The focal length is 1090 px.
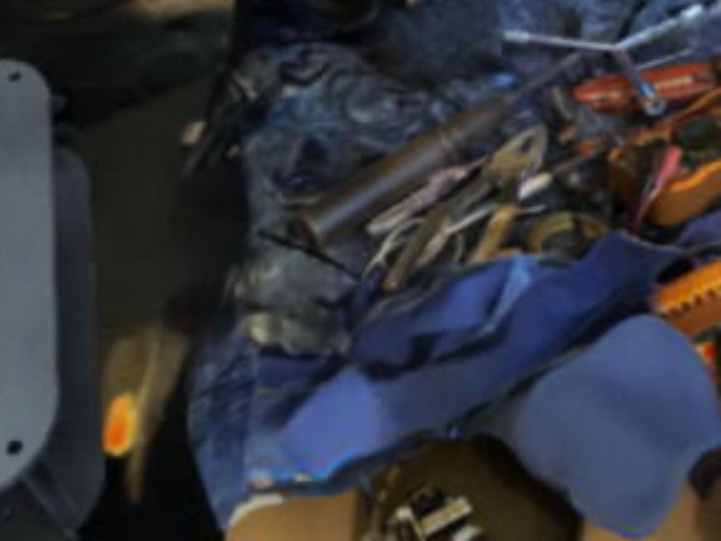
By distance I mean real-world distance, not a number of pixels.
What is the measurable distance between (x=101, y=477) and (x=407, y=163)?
1.489ft

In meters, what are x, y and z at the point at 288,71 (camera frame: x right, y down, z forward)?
(-0.058, -0.160, 0.866)

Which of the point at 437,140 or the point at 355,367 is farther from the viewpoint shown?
the point at 437,140

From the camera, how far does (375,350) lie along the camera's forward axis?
2.202ft

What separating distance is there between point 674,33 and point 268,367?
1.398 feet

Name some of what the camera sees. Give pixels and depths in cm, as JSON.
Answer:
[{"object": "screwdriver", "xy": [323, 225], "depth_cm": 74.4}, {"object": "beige pliers", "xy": [520, 168], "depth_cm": 76.7}]

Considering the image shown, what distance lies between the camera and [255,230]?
0.799m

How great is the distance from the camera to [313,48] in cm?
88.7

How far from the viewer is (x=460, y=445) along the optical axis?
0.662m

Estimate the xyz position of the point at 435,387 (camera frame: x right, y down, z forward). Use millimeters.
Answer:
(44, 67, 643)

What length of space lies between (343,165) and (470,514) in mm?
292

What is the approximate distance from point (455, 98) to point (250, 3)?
0.697 ft

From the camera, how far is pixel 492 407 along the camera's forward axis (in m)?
0.621

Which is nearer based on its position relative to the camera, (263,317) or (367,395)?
(367,395)

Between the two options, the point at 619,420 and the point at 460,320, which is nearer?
the point at 619,420

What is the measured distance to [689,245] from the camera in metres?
0.716

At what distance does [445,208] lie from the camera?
745mm

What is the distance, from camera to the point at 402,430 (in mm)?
651
